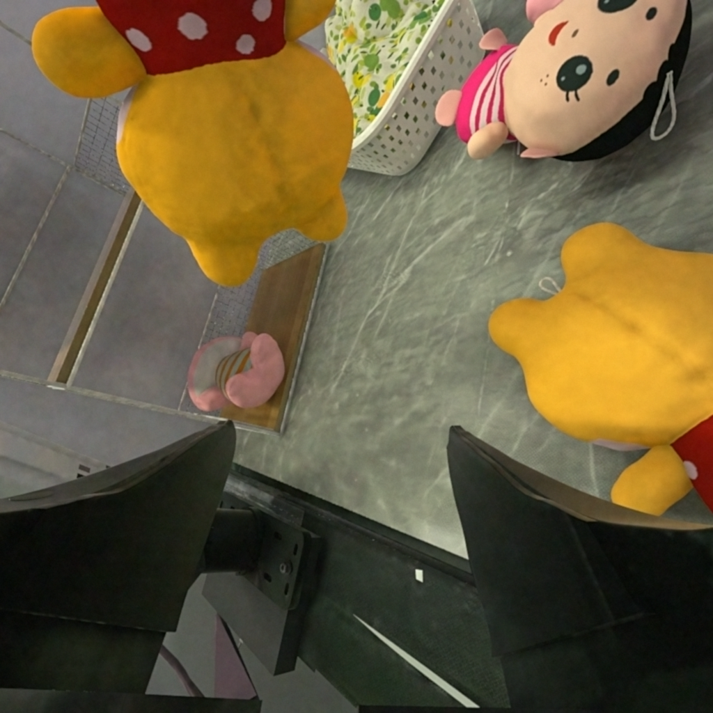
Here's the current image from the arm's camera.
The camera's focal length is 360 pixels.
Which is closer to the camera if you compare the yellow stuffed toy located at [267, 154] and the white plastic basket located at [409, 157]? yellow stuffed toy
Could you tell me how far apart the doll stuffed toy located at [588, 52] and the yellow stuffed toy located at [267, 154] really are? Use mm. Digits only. 225
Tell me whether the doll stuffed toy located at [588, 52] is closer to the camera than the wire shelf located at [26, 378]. yes
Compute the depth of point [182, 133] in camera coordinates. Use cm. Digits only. 15.2
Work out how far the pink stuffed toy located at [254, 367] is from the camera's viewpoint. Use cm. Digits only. 47.7
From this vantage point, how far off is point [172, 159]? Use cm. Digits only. 15.8
